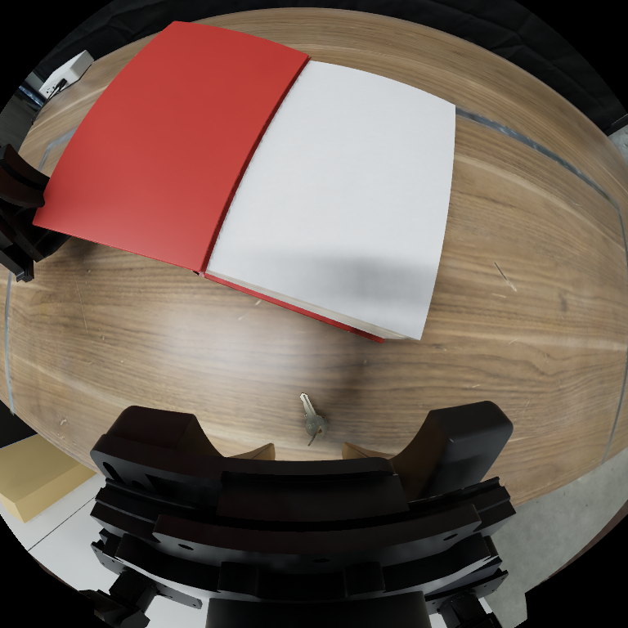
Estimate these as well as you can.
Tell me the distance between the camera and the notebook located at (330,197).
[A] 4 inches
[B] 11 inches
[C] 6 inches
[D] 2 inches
[C]
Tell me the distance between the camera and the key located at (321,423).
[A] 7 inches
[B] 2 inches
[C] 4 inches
[A]
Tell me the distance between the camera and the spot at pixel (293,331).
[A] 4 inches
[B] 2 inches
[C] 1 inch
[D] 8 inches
[D]
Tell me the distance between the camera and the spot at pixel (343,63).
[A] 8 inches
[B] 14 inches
[A]
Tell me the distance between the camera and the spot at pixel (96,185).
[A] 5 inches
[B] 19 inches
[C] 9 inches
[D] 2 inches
[A]
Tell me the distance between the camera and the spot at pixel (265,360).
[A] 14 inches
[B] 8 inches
[B]
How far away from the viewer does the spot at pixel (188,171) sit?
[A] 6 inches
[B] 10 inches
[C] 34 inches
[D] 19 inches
[A]
